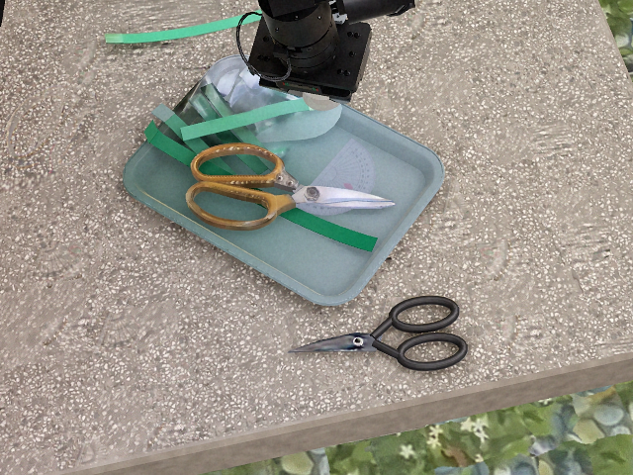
**Please report the distance between the lens and the dark scissors seen at (358, 340). In m, please. Answer in a sentence.**
From the viewpoint of this photo, the dark scissors seen at (358, 340) is 1.33 m away.

**Estimate the true distance between the strip offcut seen at (202, 103) and the dark scissors seen at (358, 340). In m, please. Answer in a sentence.**
From the strip offcut seen at (202, 103) to the dark scissors seen at (358, 340) it is 0.32 m.

**Checking: how far is the gold handled scissors seen at (277, 205) from my camera right now, in m? Answer in a sentence.**
The gold handled scissors seen at (277, 205) lies at roughly 1.40 m from the camera.

**Which is further off, the strip offcut seen at (202, 103) or the spot at pixel (288, 65)? Answer in a sentence.**
Given the strip offcut seen at (202, 103) and the spot at pixel (288, 65), the farther one from the lens is the strip offcut seen at (202, 103).

**What distance is the spot at pixel (359, 237) from the camera at, in m? Answer in a sentence.**
The range from the camera to the spot at pixel (359, 237) is 1.39 m.

**How far away does the light green strip seen at (122, 40) sit from the point where this was shot, in m? Answer in a sentence.**
The camera is separated from the light green strip seen at (122, 40) by 1.52 m.

